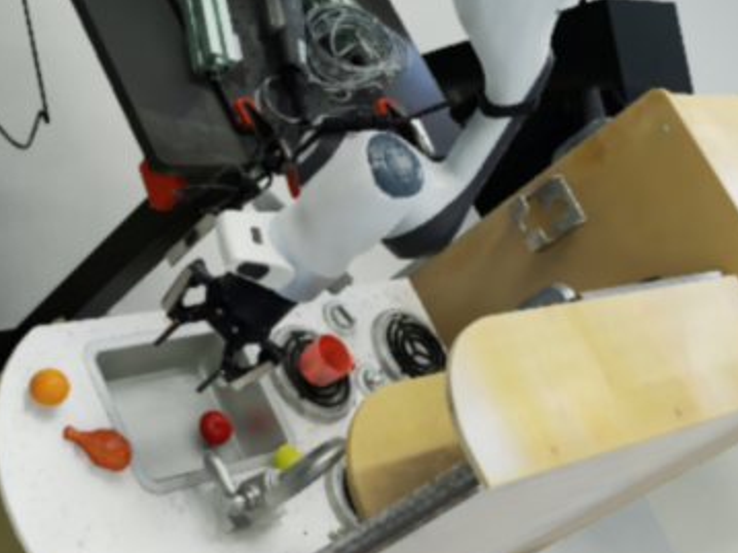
Query: Measure how far the orange cup at (x=323, y=364) and the reddish-orange drumstick at (x=105, y=449) are from each other.
[A] 0.5 ft
[B] 1.1 ft
[C] 2.4 ft
Result: [B] 1.1 ft
Query: Measure how far the tap spout at (x=325, y=453) and the coiled grey cable at (x=352, y=11) are from each other.
[A] 1.2 ft
[B] 2.2 ft
Result: [B] 2.2 ft
Query: Measure how far the dark grey cylinder at (x=280, y=17) and the spot at (x=5, y=54) are from each other.
[A] 3.1 ft
[B] 1.6 ft
[C] 6.3 ft
Result: [A] 3.1 ft
Query: Measure how far the spot at (x=420, y=186) and the spot at (x=660, y=268) are from each other.
[A] 1.7 ft
[B] 0.9 ft
Result: [A] 1.7 ft
Query: Measure how far the spot at (x=109, y=541) and the spot at (x=262, y=255) are from each other.
[A] 2.1 ft
[B] 1.1 ft
Result: [B] 1.1 ft
Query: Measure how far the spot at (x=206, y=17) and the spot at (x=50, y=418) are from each other.
[A] 0.7 ft
[B] 1.7 ft
[C] 1.1 ft
Result: [B] 1.7 ft
Query: Please tell me the depth of the orange cup at (x=323, y=364) as seen from the camera.
[A] 5.8 ft
[B] 9.1 ft
Result: [A] 5.8 ft
Query: Quick one: depth of the tap spout at (x=325, y=453)?
[A] 4.9 ft
[B] 10.5 ft
Result: [A] 4.9 ft
